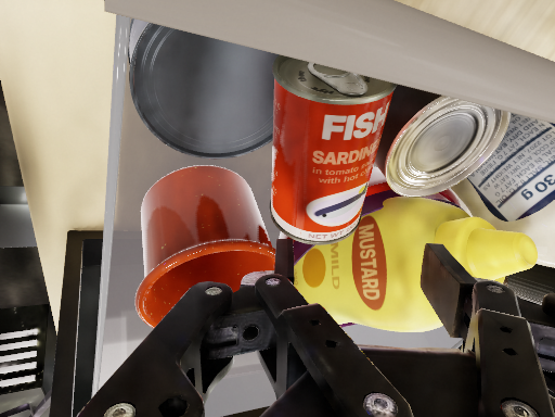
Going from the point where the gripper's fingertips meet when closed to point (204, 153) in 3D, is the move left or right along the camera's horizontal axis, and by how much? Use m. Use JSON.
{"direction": "left", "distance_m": 0.075}

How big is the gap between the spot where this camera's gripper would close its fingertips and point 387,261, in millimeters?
52

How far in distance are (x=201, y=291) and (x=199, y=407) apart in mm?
44

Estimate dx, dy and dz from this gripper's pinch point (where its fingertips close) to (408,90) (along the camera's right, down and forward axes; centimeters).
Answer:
(2.7, -7.8, 1.1)

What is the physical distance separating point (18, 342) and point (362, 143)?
191.9 centimetres

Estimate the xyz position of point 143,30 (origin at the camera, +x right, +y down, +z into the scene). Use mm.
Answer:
(-54, -71, 153)

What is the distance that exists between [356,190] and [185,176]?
0.363 feet

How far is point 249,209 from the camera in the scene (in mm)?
239

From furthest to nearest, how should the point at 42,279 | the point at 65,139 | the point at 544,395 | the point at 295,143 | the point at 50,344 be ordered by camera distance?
the point at 50,344 → the point at 42,279 → the point at 65,139 → the point at 295,143 → the point at 544,395

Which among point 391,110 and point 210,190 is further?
point 210,190

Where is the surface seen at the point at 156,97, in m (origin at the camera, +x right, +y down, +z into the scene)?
(-0.056, -0.052, 0.177)

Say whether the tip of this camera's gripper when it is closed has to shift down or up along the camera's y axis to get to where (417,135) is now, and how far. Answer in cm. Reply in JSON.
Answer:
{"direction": "up", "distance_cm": 5.8}

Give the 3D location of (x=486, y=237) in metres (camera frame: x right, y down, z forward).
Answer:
(0.098, 0.013, 0.178)

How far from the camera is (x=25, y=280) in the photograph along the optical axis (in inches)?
62.74

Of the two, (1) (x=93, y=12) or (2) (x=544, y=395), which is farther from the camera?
(1) (x=93, y=12)

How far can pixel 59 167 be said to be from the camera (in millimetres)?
238

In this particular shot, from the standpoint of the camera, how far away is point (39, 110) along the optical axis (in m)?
0.207

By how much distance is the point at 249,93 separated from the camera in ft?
0.622

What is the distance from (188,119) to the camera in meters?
0.190

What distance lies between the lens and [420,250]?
19.5cm

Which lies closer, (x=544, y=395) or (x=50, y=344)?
(x=544, y=395)

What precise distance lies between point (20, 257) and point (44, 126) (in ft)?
5.127

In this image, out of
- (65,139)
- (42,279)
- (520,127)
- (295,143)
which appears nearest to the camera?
(295,143)

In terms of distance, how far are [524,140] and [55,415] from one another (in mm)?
281

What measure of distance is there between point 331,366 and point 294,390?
1.2cm

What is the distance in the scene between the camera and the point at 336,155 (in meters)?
0.165

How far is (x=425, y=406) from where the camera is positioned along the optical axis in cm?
7.7
